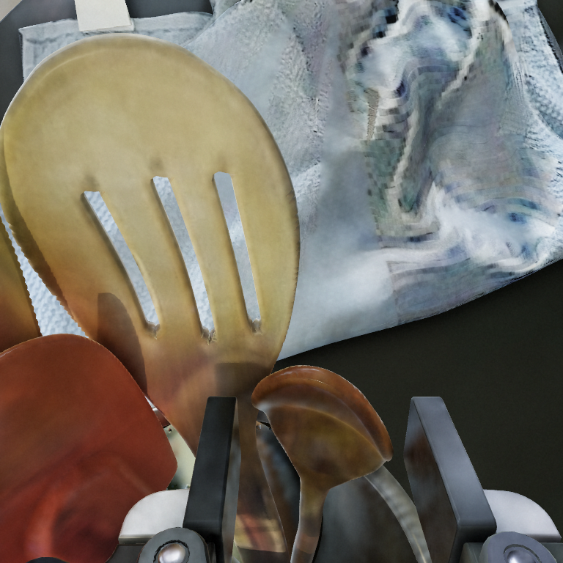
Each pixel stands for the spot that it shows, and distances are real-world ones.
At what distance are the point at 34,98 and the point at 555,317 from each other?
355 millimetres

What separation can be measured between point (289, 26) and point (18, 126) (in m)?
0.300

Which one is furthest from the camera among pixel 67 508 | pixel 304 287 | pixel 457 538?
pixel 304 287

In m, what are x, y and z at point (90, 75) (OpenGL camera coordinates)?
(-0.031, 0.033, -0.079)

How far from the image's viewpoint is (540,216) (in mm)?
344

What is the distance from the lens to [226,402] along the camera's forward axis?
0.381 feet

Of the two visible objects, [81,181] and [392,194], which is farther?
[392,194]

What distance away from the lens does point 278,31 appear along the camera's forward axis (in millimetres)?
333

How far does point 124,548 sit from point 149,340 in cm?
5.0

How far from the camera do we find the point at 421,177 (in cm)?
33.8

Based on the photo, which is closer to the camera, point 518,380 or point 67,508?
point 67,508

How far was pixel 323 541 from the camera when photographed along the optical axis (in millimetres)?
283

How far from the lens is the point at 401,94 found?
1.075 ft

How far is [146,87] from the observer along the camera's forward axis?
8.1 centimetres

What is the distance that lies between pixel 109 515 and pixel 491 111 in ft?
1.185

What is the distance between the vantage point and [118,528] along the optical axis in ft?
0.428

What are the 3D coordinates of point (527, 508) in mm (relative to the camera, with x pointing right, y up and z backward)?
(47, -43, -93)

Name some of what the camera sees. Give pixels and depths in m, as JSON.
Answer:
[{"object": "brown wooden utensil", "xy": [308, 418], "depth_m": 0.142}, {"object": "slotted wooden spoon", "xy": [132, 117], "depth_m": 0.084}]
